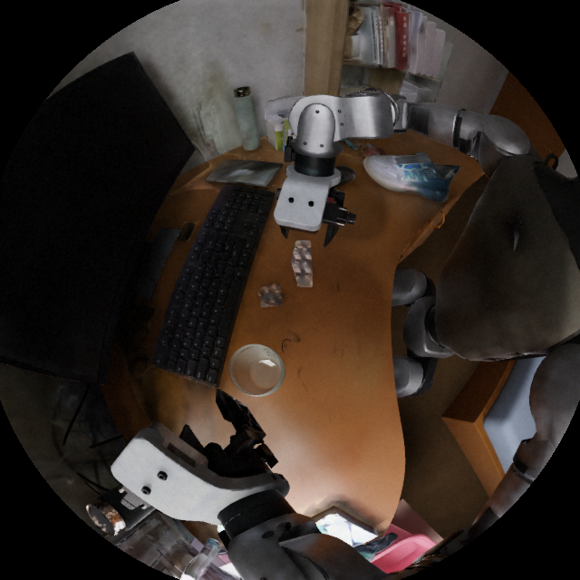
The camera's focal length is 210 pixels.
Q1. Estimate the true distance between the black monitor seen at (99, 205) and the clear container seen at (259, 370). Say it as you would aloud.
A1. Fifteen inches.

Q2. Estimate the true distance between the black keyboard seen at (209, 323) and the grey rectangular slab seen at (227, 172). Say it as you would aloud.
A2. Sixteen inches.

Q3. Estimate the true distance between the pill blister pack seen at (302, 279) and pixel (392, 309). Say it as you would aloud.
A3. Thirty-seven inches.

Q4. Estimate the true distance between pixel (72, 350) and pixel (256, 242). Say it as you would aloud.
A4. Fifteen inches.

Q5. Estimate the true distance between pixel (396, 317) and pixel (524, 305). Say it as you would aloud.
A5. Forty-four inches.

